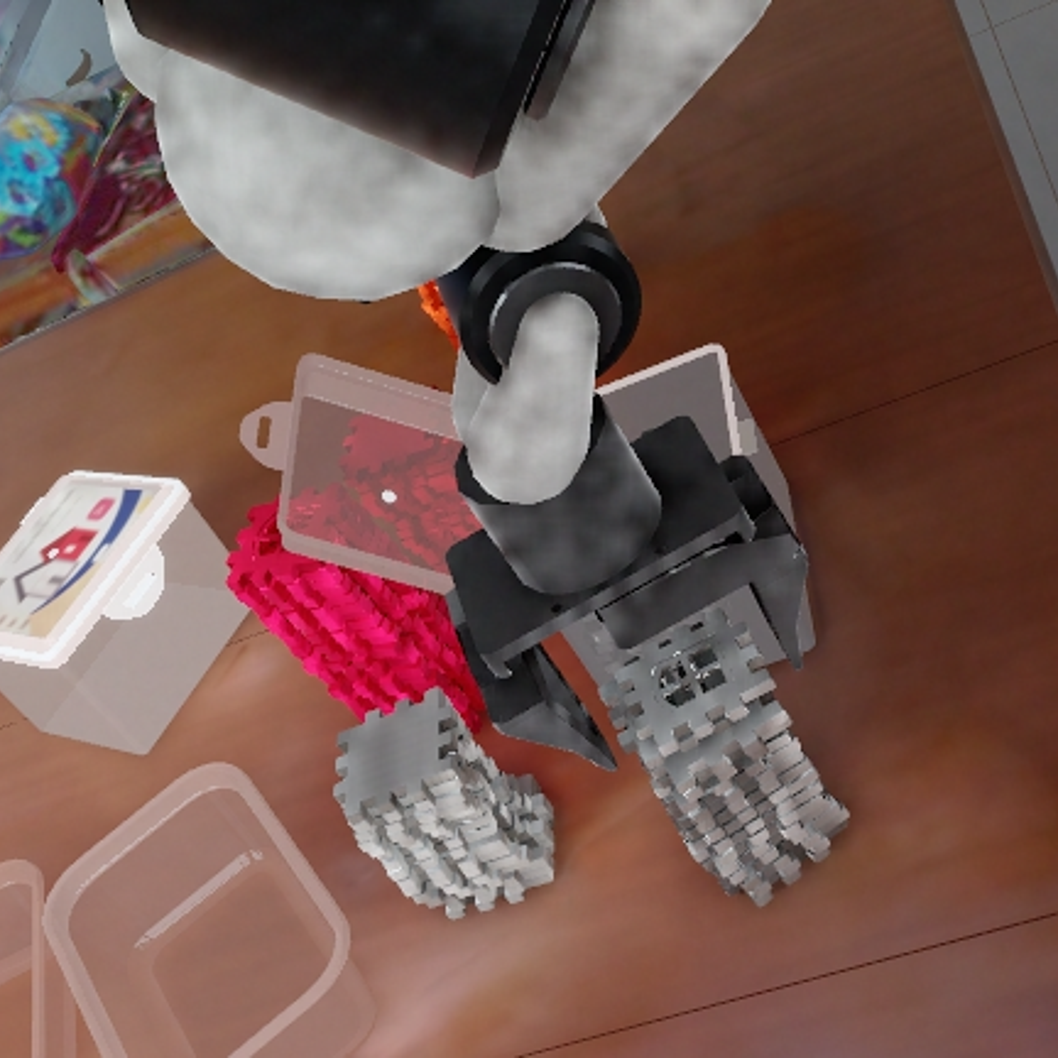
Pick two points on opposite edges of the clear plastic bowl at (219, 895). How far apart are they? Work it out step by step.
Real size: about 11.3 cm
Edges: (93, 1035), (319, 879)
Size in pixels = sqrt((319 - 93)^2 + (1035 - 879)^2) = 275 px
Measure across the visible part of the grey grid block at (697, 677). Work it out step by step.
Real size: about 5.4 cm
Edges: (629, 712), (756, 649)
Size in pixels = sqrt((756 - 629)^2 + (712 - 649)^2) = 142 px
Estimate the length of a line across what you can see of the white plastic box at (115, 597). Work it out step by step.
Real size: about 15.0 cm
Edges: (22, 714), (191, 504)
Size in pixels = sqrt((191 - 22)^2 + (714 - 504)^2) = 270 px
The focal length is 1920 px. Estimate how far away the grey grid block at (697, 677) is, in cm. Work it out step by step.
Distance from the camera = focal length * real size / size in pixels = 1920 * 5.4 / 142 = 73.0 cm
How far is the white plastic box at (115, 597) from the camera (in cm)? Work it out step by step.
Distance from the camera = focal length * real size / size in pixels = 1920 * 15.0 / 270 = 106.7 cm
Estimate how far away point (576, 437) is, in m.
0.607
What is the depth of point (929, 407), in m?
0.894
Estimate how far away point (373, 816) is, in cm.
76.8
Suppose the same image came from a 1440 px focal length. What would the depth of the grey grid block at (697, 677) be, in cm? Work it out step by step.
Distance from the camera = focal length * real size / size in pixels = 1440 * 5.4 / 142 = 54.8 cm
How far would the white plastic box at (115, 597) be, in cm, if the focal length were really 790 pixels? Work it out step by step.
Distance from the camera = focal length * real size / size in pixels = 790 * 15.0 / 270 = 43.9 cm
